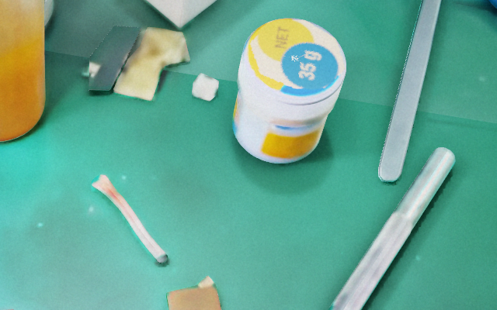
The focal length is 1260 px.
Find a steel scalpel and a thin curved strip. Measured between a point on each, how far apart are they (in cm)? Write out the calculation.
Steel scalpel: pixel (356, 295), depth ≈ 36.1 cm
Thin curved strip: pixel (145, 239), depth ≈ 36.9 cm
Difference in the image plane ≈ 6.3 cm
Depth difference = 36.9 - 36.1 = 0.8 cm
Distance = sqrt(difference in the image plane^2 + depth difference^2) = sqrt(6.3^2 + 0.8^2) = 6.4 cm
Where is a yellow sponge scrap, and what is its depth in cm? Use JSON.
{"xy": [138, 73], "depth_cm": 39.9}
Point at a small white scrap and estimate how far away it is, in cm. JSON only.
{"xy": [210, 87], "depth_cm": 40.0}
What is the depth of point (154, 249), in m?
0.368
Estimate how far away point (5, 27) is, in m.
0.334
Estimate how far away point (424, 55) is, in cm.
41.4
